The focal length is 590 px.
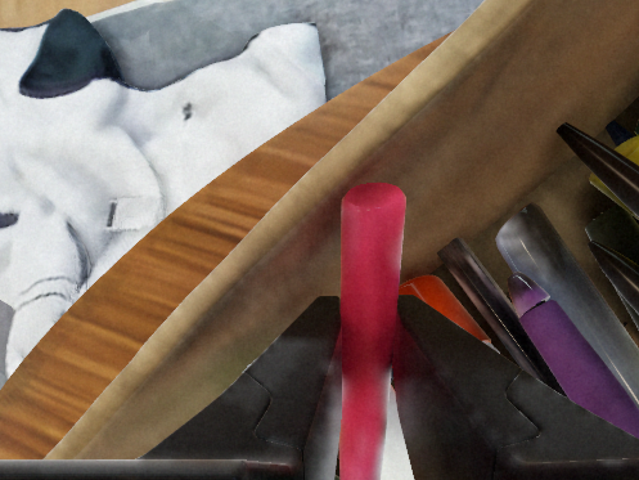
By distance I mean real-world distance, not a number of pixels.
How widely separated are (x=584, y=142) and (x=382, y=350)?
0.066 metres

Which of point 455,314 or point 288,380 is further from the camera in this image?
point 455,314

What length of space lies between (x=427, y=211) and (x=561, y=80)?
0.037 m

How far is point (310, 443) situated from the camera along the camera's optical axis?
0.062 metres

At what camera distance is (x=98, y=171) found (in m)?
0.802

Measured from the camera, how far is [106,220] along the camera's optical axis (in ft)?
2.570

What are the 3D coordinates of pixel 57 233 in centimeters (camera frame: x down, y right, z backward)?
(-0.9, -35.9, -79.4)

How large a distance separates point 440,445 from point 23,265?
860 millimetres

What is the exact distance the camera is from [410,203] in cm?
11.9

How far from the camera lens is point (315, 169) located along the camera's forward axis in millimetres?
82

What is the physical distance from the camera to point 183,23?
0.815m

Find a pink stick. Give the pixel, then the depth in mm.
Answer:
(363, 364), 99 mm

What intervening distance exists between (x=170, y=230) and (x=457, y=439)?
0.577ft

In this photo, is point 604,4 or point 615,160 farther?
point 615,160

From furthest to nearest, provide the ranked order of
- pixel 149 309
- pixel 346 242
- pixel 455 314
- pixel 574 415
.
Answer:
pixel 149 309 > pixel 455 314 > pixel 346 242 > pixel 574 415

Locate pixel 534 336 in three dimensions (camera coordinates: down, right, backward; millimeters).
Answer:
(22, 49, -134)

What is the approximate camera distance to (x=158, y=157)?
0.783m

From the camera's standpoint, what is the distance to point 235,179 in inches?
8.35
